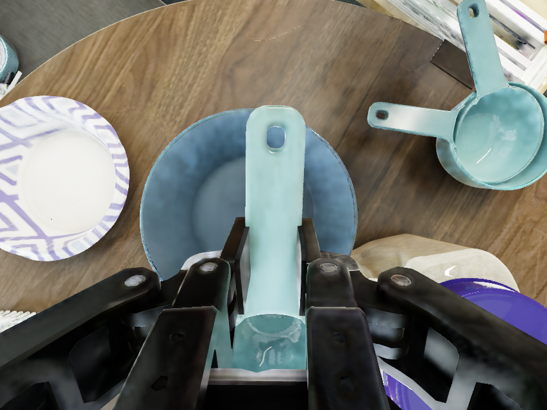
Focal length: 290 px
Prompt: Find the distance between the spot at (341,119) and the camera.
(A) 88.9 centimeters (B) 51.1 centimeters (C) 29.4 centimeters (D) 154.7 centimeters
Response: C

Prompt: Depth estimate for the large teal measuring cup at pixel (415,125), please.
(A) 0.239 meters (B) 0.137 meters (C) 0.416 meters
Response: A

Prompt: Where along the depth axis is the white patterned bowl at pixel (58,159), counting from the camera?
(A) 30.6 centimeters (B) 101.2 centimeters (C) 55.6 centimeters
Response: A

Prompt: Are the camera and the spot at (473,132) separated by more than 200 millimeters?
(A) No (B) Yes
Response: B

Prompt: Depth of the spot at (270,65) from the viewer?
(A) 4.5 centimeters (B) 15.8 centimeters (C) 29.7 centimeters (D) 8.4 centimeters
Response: C

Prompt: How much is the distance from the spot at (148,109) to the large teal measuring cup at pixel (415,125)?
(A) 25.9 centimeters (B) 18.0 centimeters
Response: A

